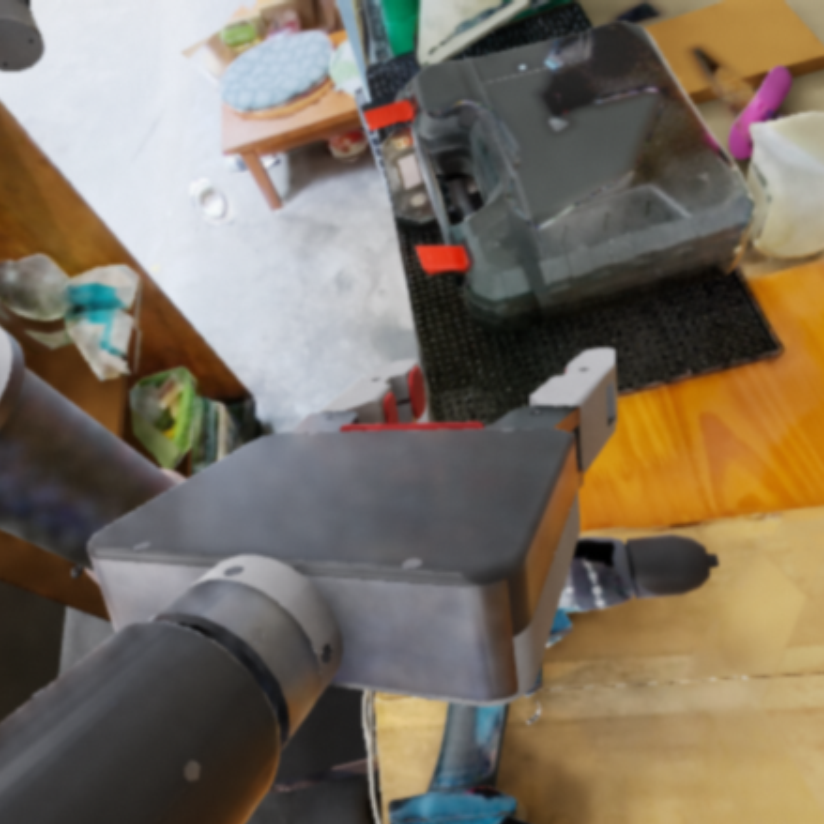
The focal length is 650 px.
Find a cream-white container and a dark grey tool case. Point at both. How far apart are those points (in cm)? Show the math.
Cream-white container: pixel (804, 186), depth ≈ 56.5 cm
Dark grey tool case: pixel (573, 231), depth ≈ 54.5 cm
Gap in the image plane ≈ 21.0 cm
Depth gap = 56.5 − 54.5 = 2.0 cm
Total distance = √(gap in the image plane² + depth gap²) = √(21.0² + 2.0²) = 21.1 cm
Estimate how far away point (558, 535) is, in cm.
20.8
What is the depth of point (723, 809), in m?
0.401
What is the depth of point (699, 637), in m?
0.450
